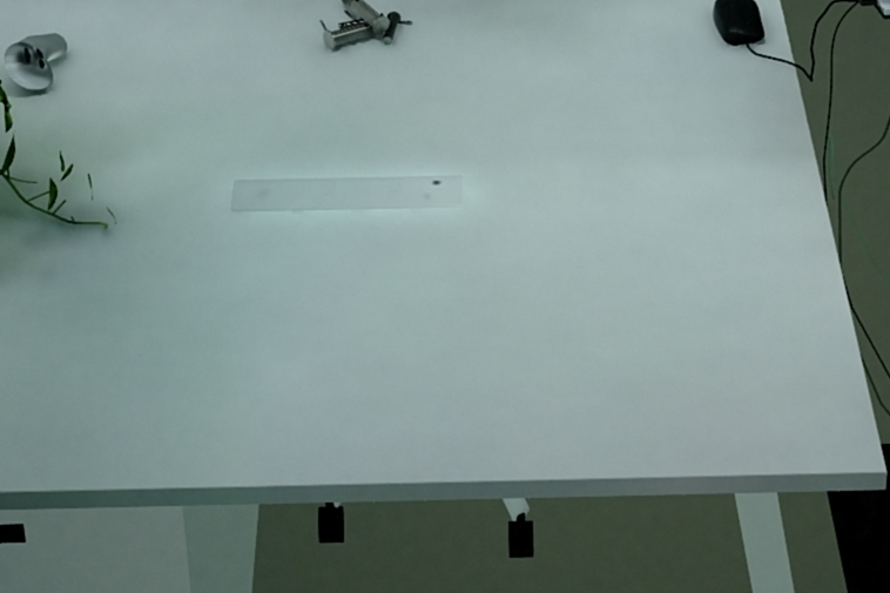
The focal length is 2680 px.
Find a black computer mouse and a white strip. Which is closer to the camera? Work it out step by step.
Black computer mouse: pixel (737, 12), depth ≈ 374.6 cm
White strip: pixel (326, 199), depth ≈ 338.8 cm
Comparison: 338.8 < 374.6
Closer to the camera: white strip
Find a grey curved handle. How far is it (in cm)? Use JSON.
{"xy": [32, 73], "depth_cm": 359.8}
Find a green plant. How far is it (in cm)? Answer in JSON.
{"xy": [12, 153], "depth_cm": 329.6}
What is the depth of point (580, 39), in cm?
374.9
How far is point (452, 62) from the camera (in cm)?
369.0
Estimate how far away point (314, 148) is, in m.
3.498
